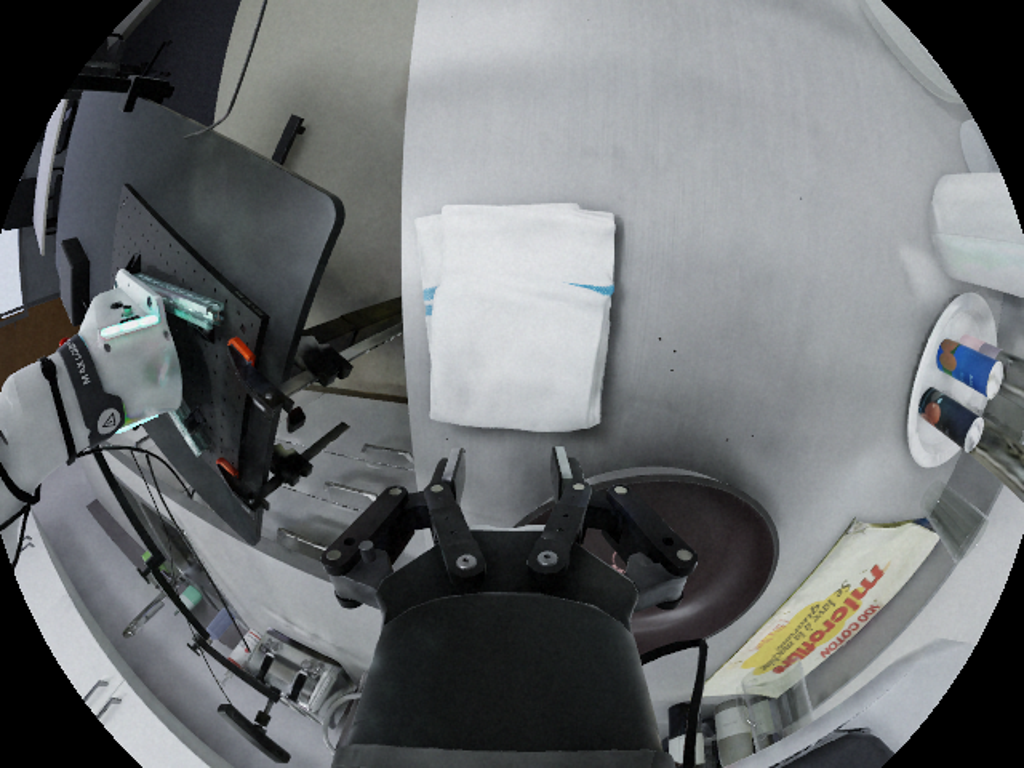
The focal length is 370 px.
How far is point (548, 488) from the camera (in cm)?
36.4
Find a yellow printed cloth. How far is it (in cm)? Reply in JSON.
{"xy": [861, 576], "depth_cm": 32.6}
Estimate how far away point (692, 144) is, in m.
0.228
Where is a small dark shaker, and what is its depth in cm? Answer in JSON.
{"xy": [927, 408], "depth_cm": 22.4}
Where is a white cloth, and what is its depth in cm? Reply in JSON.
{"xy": [516, 338], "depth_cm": 28.9}
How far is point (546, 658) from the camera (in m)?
0.057
